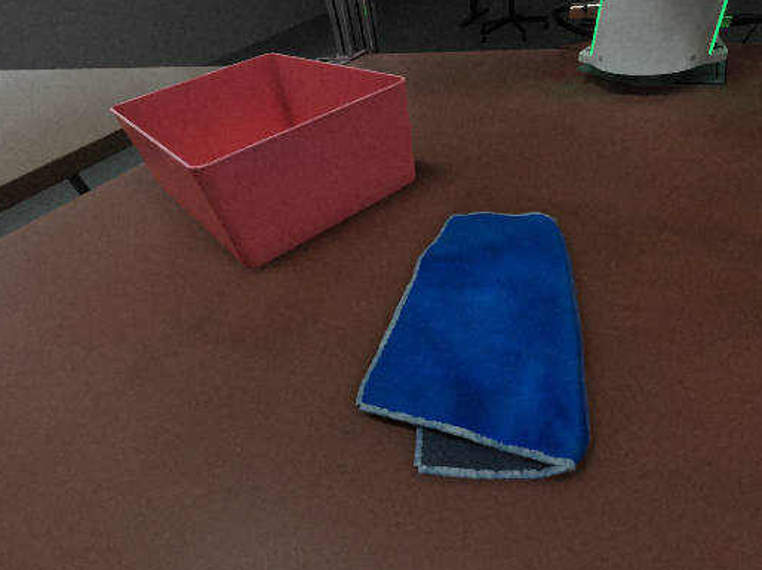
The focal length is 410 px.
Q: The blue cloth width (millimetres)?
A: The blue cloth: about 140 millimeters.
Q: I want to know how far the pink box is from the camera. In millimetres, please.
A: It's roughly 667 millimeters from the lens.
